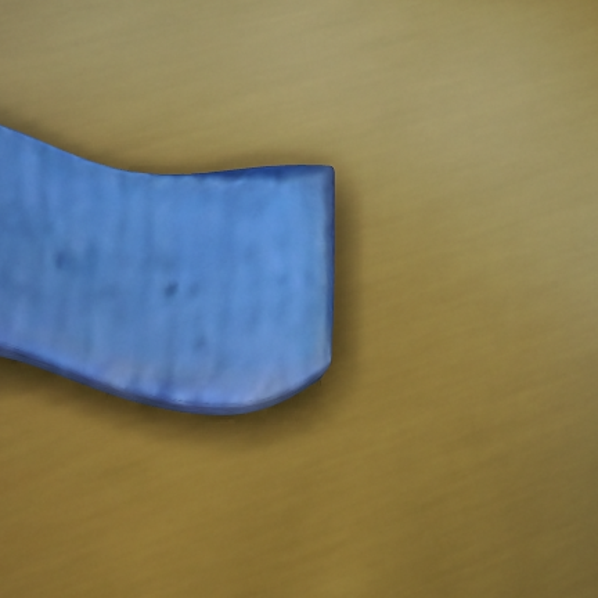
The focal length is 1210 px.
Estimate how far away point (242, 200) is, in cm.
31.7
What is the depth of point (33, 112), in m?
0.328
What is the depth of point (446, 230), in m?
0.346
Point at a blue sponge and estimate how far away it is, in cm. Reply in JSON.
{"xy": [26, 260], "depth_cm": 30.1}
